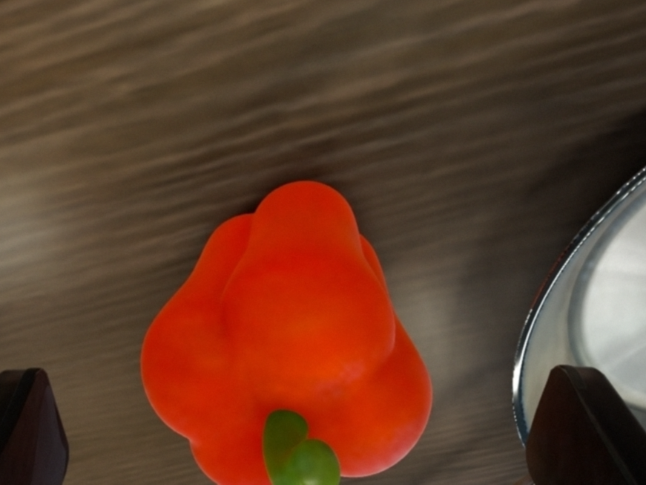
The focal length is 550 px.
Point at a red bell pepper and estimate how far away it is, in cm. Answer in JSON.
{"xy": [264, 376], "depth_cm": 8.2}
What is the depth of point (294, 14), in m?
0.12
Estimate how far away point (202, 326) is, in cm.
8.6
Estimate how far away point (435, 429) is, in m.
0.17
